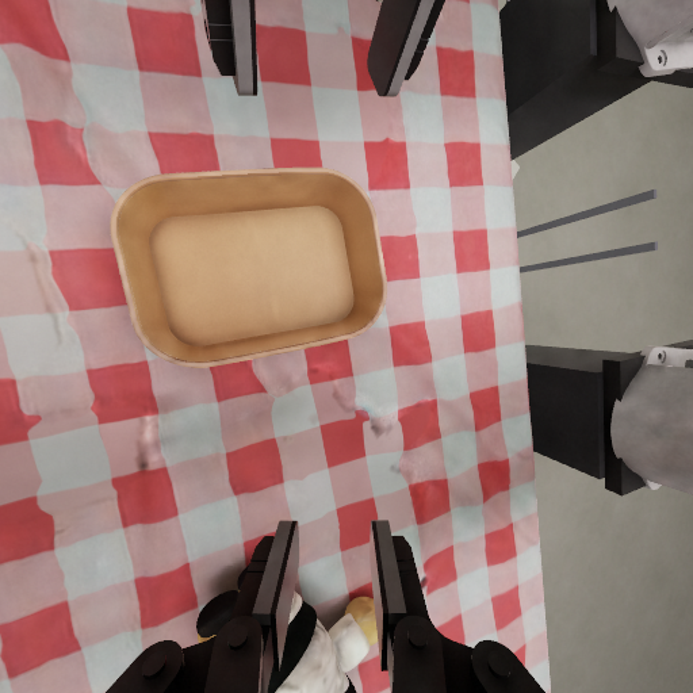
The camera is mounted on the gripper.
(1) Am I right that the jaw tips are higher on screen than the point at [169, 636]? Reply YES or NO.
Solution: YES
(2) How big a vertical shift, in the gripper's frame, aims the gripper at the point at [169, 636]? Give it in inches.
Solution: down: 6.9 inches
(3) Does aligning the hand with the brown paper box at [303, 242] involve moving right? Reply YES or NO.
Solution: NO
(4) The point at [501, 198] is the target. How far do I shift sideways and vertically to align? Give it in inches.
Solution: right: 6.3 inches, up: 6.7 inches
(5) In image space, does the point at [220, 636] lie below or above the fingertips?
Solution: below
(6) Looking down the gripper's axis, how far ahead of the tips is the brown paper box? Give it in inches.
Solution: 6.8 inches
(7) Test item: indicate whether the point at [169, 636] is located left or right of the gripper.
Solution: left
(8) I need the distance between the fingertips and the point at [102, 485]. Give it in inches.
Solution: 8.1 inches
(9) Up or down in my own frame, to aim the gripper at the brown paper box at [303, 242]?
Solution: up
